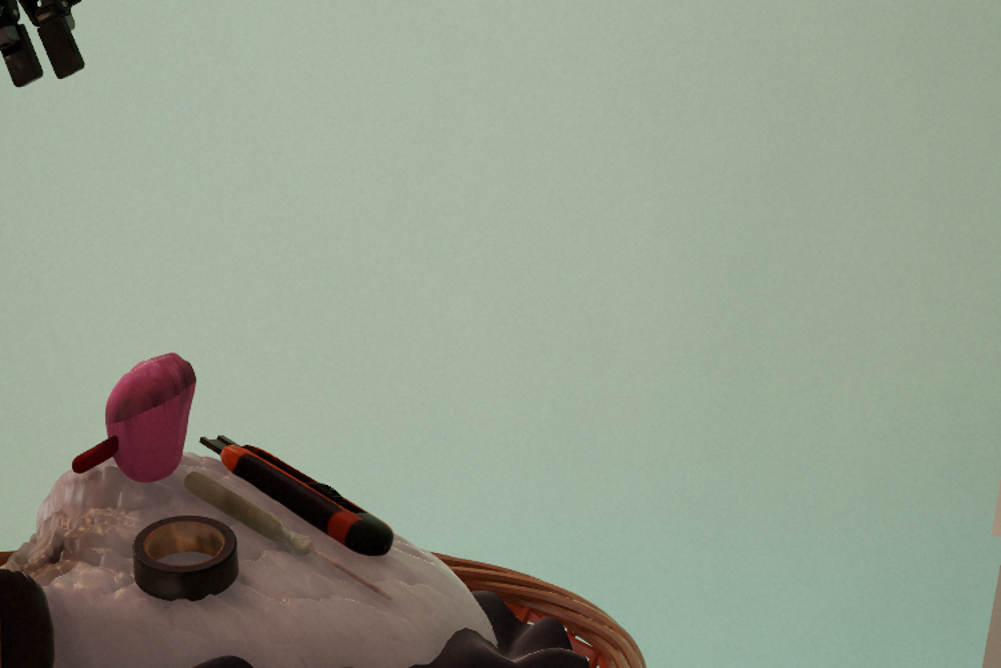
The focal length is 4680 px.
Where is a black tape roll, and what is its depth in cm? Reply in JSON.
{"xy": [214, 543], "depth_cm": 244.5}
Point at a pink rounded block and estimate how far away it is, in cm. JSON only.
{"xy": [138, 413], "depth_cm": 249.1}
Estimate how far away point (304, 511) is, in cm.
249.5
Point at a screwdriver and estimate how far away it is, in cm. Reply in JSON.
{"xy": [212, 497], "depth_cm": 248.8}
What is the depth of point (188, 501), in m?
2.50
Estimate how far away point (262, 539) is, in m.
2.47
